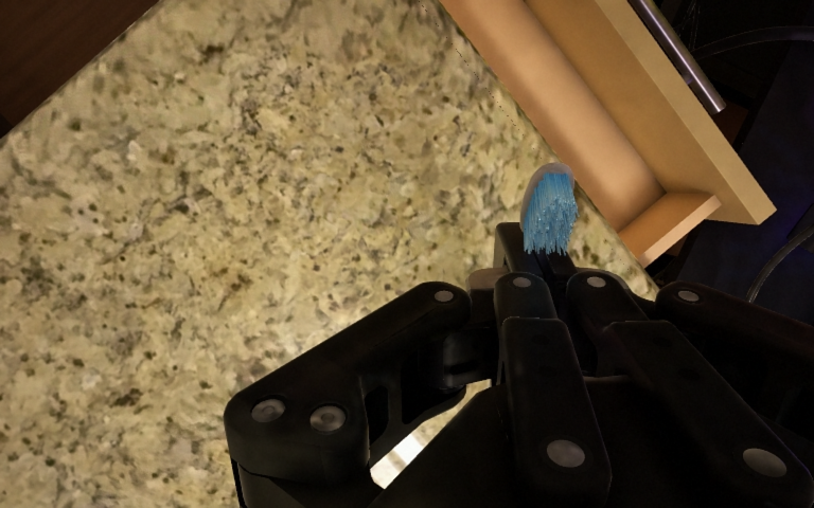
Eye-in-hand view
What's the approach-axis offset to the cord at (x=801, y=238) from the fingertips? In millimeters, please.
249
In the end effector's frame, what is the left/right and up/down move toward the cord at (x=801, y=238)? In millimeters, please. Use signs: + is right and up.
+268, -104
